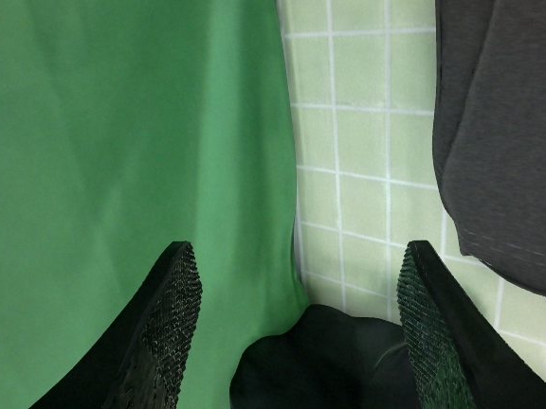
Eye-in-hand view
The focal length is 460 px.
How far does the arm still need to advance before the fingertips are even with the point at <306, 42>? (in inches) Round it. 8
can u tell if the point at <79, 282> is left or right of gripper left
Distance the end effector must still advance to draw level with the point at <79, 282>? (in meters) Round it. 0.07
